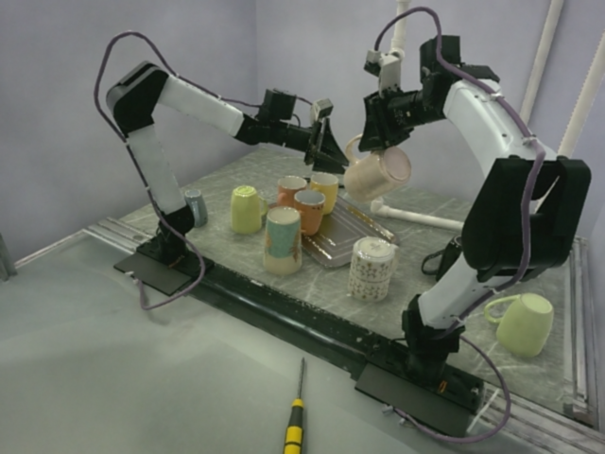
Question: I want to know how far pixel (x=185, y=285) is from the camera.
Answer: 881 millimeters

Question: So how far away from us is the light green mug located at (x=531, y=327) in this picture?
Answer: 727 millimeters

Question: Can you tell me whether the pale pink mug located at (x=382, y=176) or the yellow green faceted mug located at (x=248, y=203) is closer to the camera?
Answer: the pale pink mug

